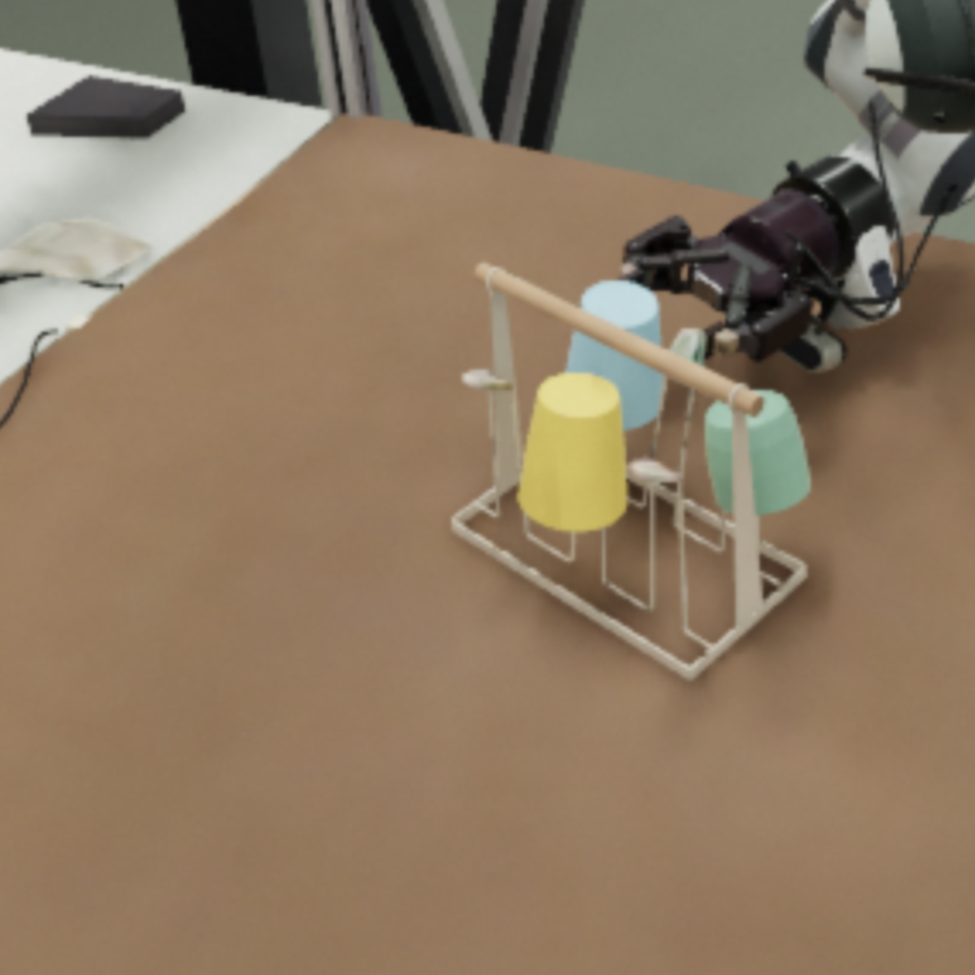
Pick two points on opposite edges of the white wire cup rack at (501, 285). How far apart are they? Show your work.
True size ≈ 26.7 cm
Edges: (479, 369), (807, 576)
Size in pixels = √((807 - 479)² + (576 - 369)²) = 388 px
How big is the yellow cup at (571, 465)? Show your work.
True size ≈ 10.1 cm
Edges: (571, 373), (571, 530)
Size in pixels = 530 - 373 = 157 px
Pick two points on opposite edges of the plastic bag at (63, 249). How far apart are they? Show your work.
True size ≈ 14.0 cm
Edges: (4, 249), (149, 249)
Size in pixels = 149 - 4 = 145 px
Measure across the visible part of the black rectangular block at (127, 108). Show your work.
True size ≈ 15.1 cm
Edges: (41, 105), (184, 110)
Size in pixels = √((184 - 41)² + (110 - 105)²) = 143 px
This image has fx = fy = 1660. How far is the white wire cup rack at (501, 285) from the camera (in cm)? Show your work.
Distance from the camera = focal length · true size / size in pixels = 1660 · 26.7 / 388 = 114.2 cm
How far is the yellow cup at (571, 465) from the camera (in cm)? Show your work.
Distance from the camera = focal length · true size / size in pixels = 1660 · 10.1 / 157 = 106.8 cm
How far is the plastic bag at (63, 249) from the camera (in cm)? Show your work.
Distance from the camera = focal length · true size / size in pixels = 1660 · 14.0 / 145 = 160.3 cm
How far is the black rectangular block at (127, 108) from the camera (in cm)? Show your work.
Distance from the camera = focal length · true size / size in pixels = 1660 · 15.1 / 143 = 175.3 cm
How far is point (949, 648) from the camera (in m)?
1.08
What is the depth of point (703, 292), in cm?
123.1
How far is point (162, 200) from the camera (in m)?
1.64
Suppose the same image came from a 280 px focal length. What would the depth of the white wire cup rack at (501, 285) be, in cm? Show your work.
Distance from the camera = focal length · true size / size in pixels = 280 · 26.7 / 388 = 19.3 cm
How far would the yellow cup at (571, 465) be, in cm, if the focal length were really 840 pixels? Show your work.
Distance from the camera = focal length · true size / size in pixels = 840 · 10.1 / 157 = 54.0 cm
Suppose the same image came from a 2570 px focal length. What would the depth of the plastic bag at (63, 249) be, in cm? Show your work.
Distance from the camera = focal length · true size / size in pixels = 2570 · 14.0 / 145 = 248.1 cm
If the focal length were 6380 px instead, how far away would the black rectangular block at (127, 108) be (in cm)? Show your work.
Distance from the camera = focal length · true size / size in pixels = 6380 · 15.1 / 143 = 673.7 cm
